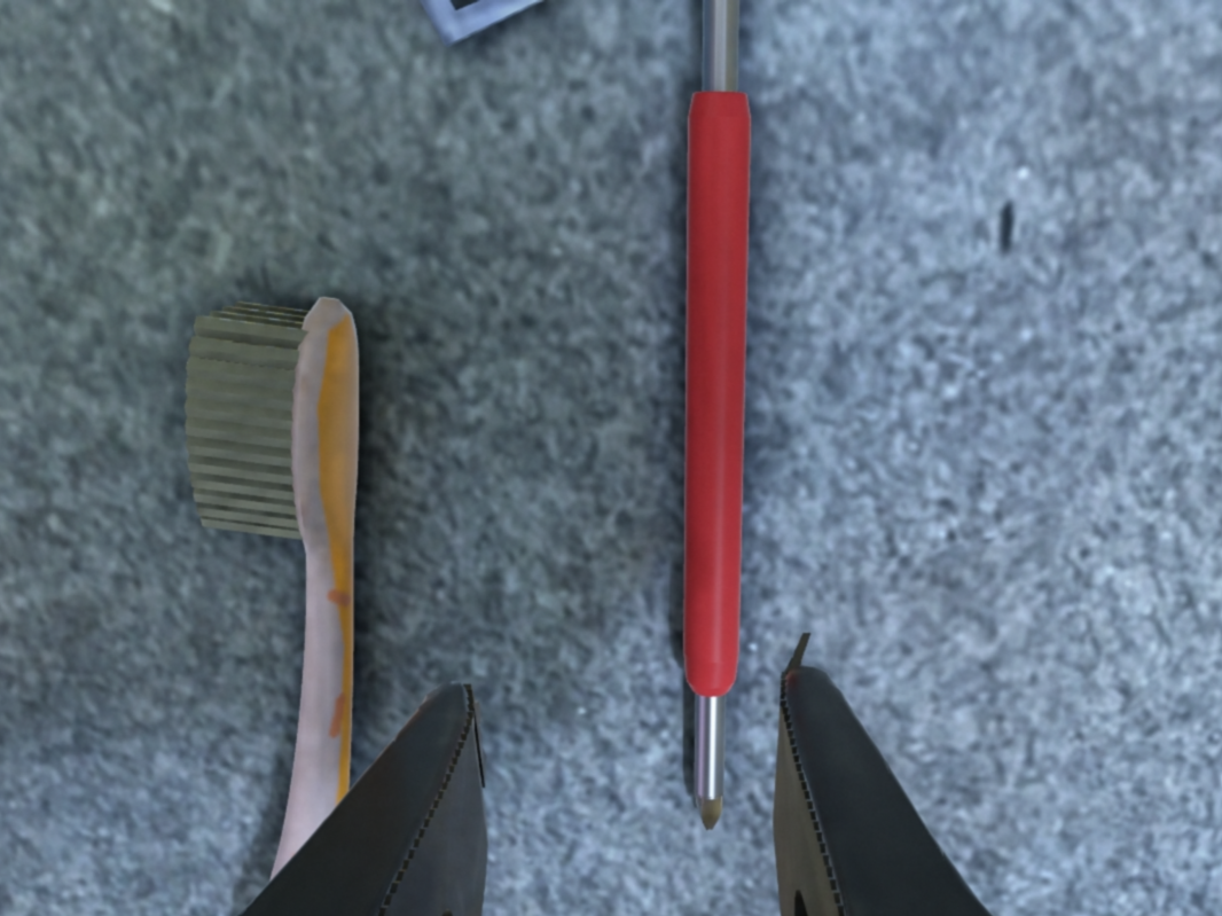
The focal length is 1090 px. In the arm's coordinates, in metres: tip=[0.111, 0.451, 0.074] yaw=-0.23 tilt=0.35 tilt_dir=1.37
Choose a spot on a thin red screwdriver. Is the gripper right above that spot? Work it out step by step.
Thin red screwdriver: pixel (707, 351)
Where the gripper would land: (645, 601)
Offset right in the picture ~ 0.007 m
Offset up in the picture ~ 0.031 m
Picture right, in the arm's axes = (cos(yaw), sin(yaw)) = (cos(-0.23), sin(-0.23)) = (0.974, -0.228)
Picture up, in the arm's axes = (-sin(yaw), cos(yaw)) = (0.228, 0.974)
Move = offset right * picture right + offset up * picture up = 0.007 * (0.974, -0.228) + 0.031 * (0.228, 0.974) = (0.014, 0.029) m
Goal = tip + move = (0.111, 0.451) + (0.014, 0.029) = (0.125, 0.480) m
Distance to move = sqrt(0.014**2 + 0.029**2) = 0.032 m
Lined up (within 0.02 m)? 0.032 >= 0.02, so no
